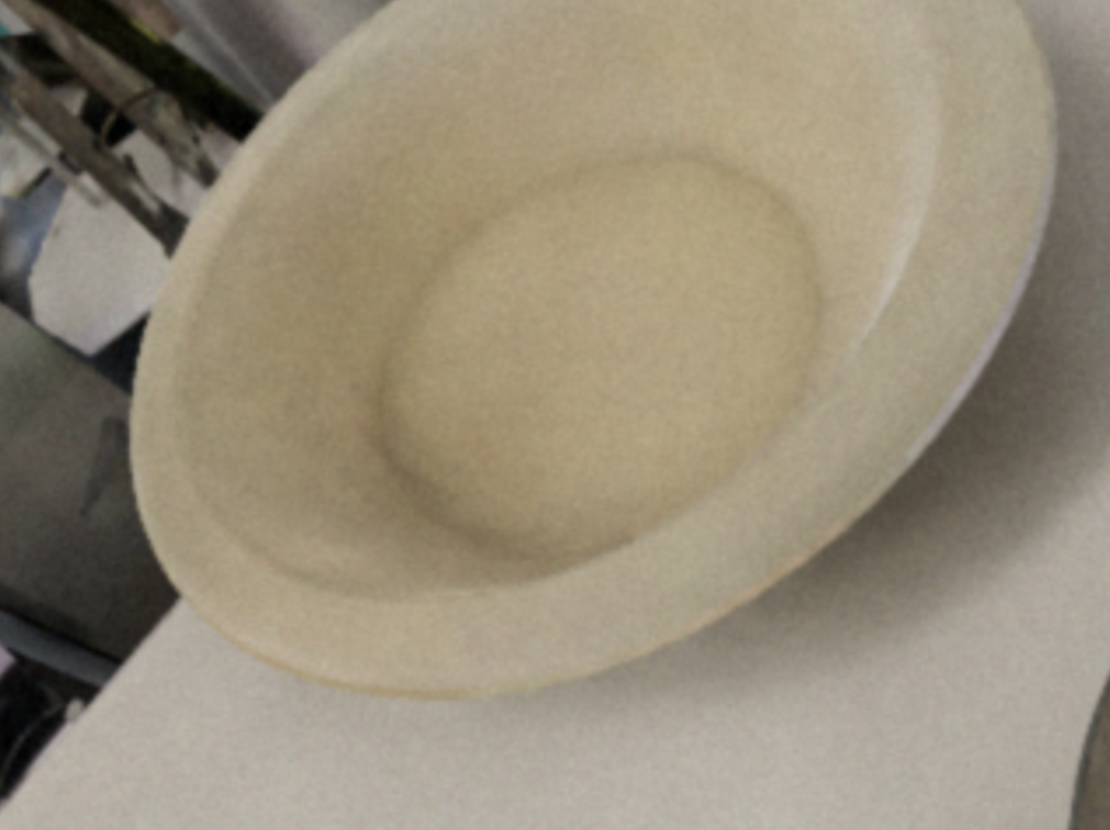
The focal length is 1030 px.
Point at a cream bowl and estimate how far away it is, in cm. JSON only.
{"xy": [786, 120], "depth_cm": 18.5}
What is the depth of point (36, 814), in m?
0.21
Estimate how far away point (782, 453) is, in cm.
12.1
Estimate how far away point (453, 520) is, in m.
0.19
